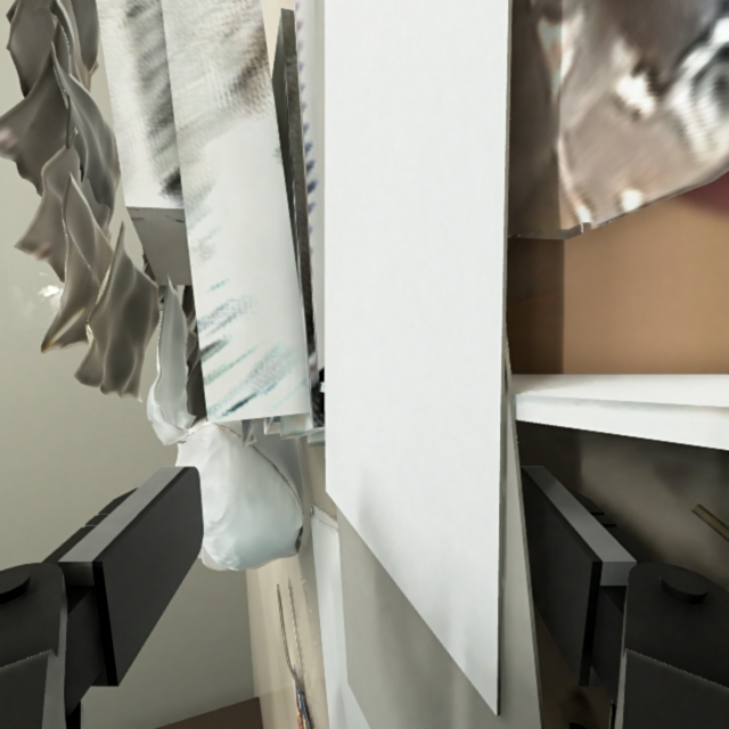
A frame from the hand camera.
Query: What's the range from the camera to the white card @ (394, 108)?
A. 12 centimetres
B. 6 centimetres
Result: A.
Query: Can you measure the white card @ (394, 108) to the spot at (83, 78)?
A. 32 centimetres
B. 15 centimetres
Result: A.
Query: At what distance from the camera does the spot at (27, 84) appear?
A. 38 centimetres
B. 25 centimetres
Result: B.
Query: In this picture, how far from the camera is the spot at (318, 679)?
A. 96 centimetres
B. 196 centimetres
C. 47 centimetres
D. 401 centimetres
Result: C.
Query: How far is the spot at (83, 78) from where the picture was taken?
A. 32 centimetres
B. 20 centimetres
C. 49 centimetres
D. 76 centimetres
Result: A.
